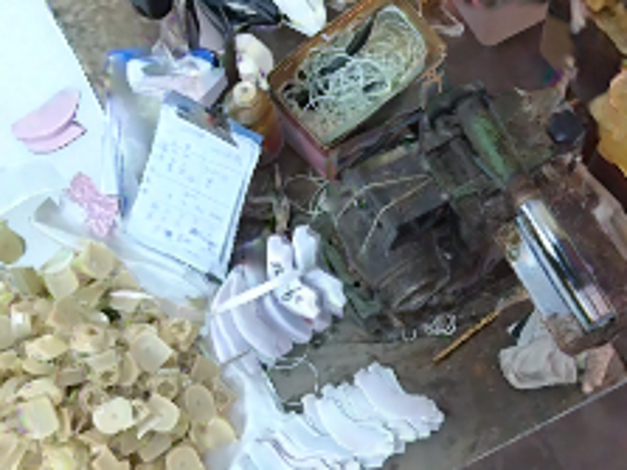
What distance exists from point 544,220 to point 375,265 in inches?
9.16

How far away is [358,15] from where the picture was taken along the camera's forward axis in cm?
185.3

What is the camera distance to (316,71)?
184.0 cm

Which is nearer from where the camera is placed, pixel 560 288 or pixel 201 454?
pixel 560 288

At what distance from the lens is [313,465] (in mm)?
1761

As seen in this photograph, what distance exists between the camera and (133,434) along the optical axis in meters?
1.706

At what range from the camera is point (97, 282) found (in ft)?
5.945

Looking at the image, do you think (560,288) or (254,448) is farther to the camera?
(254,448)

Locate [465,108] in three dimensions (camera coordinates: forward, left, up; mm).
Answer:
(1641, -189, 158)

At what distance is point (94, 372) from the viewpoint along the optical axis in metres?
1.702

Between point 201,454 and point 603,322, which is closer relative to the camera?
point 603,322

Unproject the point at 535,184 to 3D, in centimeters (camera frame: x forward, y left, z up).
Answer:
(164.0, -27.6, 6.3)

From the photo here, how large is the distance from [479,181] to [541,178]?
80 millimetres

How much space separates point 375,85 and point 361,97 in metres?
0.026

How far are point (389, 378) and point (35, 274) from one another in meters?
0.507

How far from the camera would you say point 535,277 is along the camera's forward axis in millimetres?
1618

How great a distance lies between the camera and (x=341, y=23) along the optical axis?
1.838 metres
